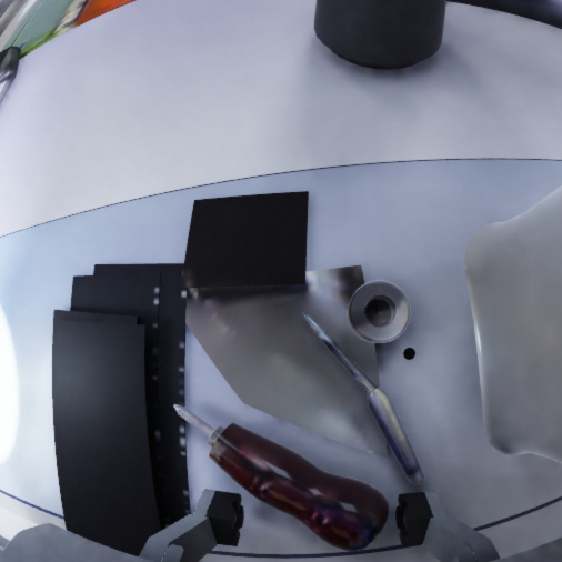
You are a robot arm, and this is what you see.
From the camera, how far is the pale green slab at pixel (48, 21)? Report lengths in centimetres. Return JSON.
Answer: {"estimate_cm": 24.7}
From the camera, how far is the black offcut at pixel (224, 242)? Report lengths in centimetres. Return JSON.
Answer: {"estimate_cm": 14.9}
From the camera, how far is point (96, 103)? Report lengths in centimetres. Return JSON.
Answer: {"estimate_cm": 18.9}
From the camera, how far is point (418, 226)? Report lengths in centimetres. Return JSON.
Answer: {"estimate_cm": 13.8}
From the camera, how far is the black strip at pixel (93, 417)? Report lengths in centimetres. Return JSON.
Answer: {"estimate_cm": 13.6}
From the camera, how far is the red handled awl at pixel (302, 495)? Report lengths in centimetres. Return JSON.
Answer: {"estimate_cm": 10.3}
